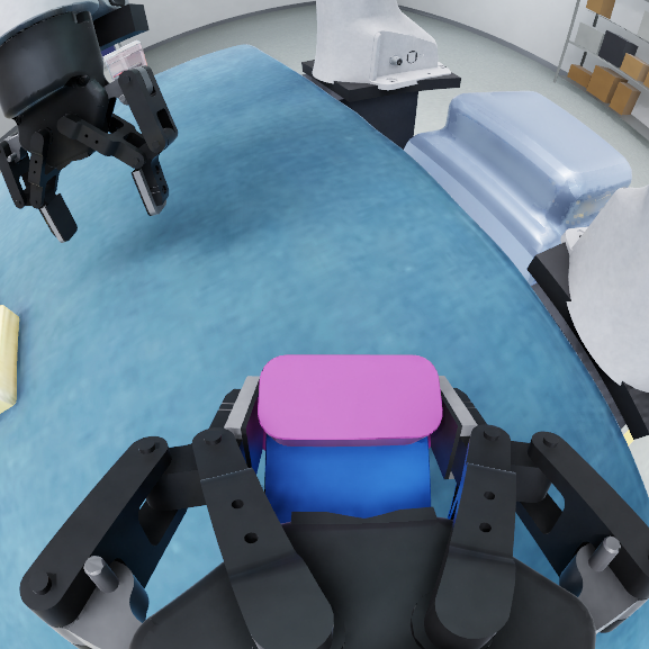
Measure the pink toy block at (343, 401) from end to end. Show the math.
Real size ≈ 5.8 cm
Opposite edges: (258, 402), (440, 400)
Size in pixels = sqrt((440 - 258)^2 + (402 - 400)^2) = 182 px
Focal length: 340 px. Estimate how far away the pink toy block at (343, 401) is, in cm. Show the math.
Distance = focal length * real size / size in pixels = 340 * 5.8 / 182 = 10.8 cm
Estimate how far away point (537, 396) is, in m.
0.203
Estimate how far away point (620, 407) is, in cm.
19.1
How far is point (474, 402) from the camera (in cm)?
20.6
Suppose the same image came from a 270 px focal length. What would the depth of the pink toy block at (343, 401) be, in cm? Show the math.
Distance = focal length * real size / size in pixels = 270 * 5.8 / 182 = 8.6 cm
